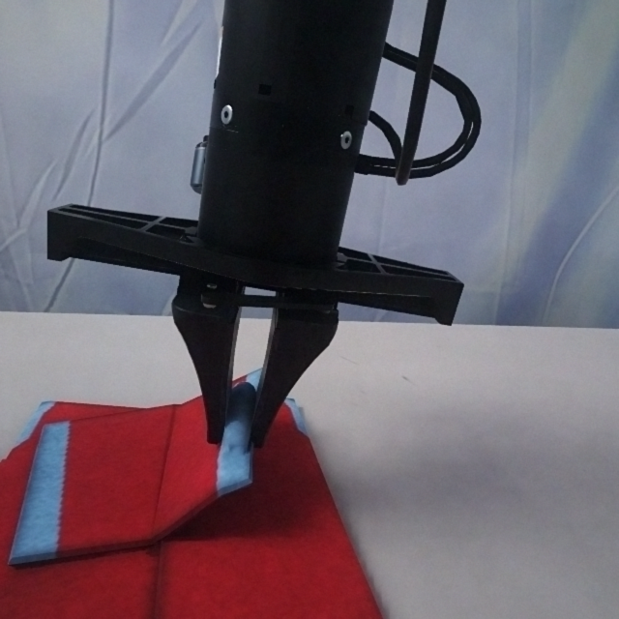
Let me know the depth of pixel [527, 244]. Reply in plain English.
Seen from the camera, pixel [527, 244] lies at a depth of 749 millimetres.
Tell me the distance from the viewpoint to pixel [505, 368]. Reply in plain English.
The image puts pixel [505, 368] at a depth of 475 millimetres.
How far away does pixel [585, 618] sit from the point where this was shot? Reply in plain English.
The range from the camera to pixel [585, 618] is 187 millimetres.
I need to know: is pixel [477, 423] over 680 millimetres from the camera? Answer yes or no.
no
